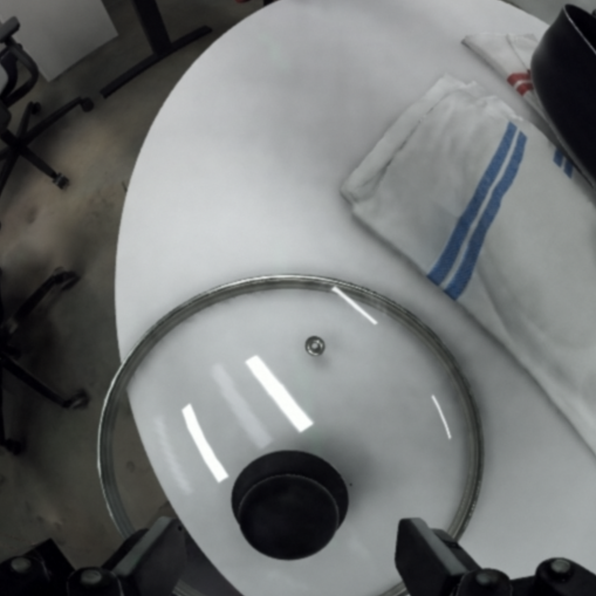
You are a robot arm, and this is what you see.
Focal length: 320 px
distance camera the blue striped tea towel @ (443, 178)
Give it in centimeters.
around 20.1 centimeters
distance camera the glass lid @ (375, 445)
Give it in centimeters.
around 14.6 centimeters
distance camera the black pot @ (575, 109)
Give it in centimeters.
around 16.8 centimeters
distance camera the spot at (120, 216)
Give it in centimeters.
around 94.6 centimeters
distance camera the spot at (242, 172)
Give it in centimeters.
around 20.9 centimeters
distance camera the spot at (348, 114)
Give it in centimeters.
around 22.1 centimeters
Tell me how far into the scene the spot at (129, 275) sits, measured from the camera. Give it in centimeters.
around 19.4 centimeters
